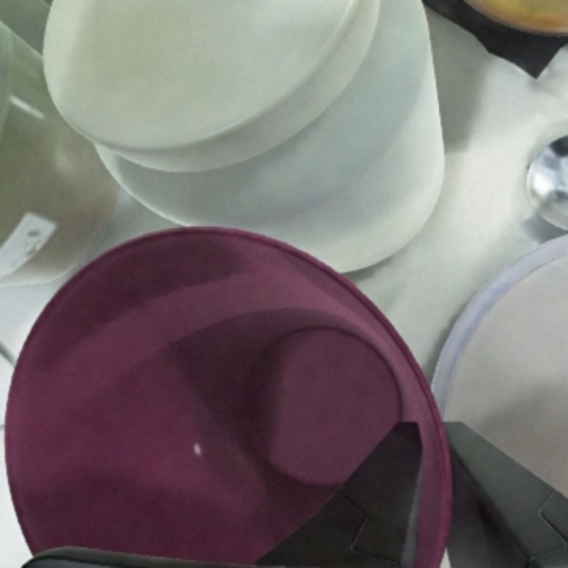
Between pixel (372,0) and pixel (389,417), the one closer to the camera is pixel (372,0).
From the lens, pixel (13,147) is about 20.2 centimetres away.
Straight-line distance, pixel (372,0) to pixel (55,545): 13.1 centimetres.
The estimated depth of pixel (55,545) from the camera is 11.1 centimetres.
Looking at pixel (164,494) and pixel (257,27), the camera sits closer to pixel (257,27).
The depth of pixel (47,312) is 10.7 centimetres.
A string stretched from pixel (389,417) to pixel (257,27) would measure 13.1 centimetres.
